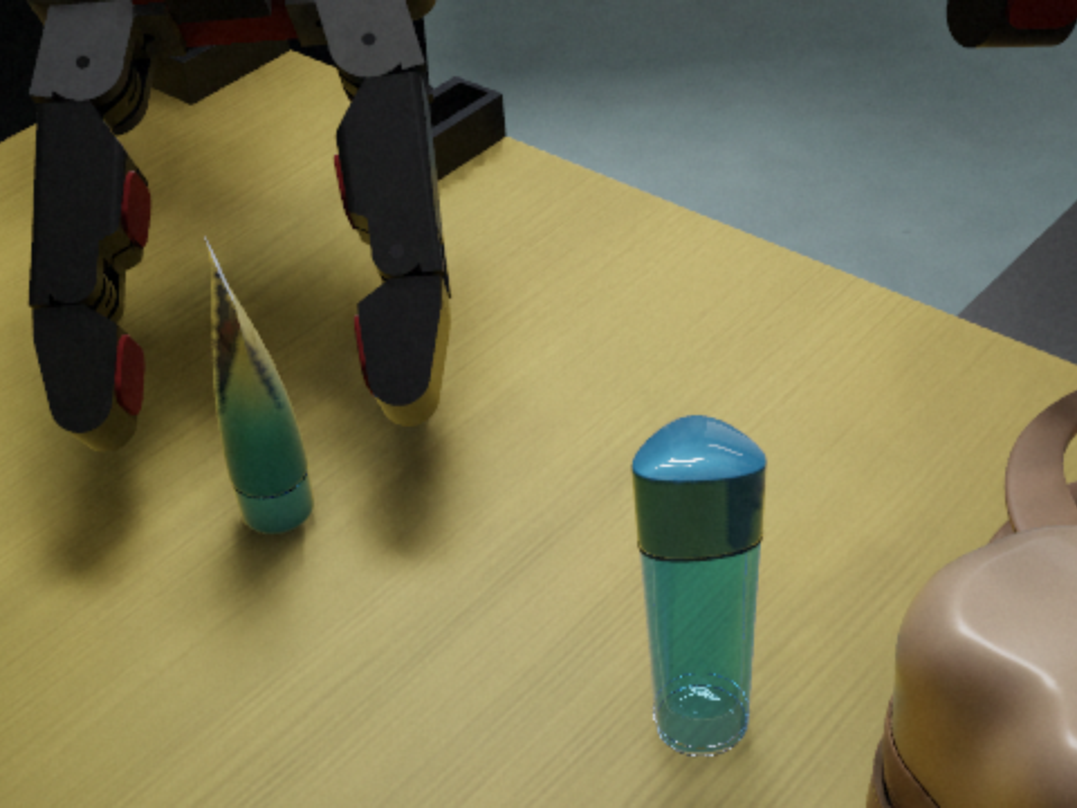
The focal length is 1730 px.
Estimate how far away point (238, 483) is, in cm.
71.1
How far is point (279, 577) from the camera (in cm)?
70.9
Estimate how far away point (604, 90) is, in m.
2.449
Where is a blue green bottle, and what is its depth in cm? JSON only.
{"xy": [696, 717], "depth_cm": 61.3}
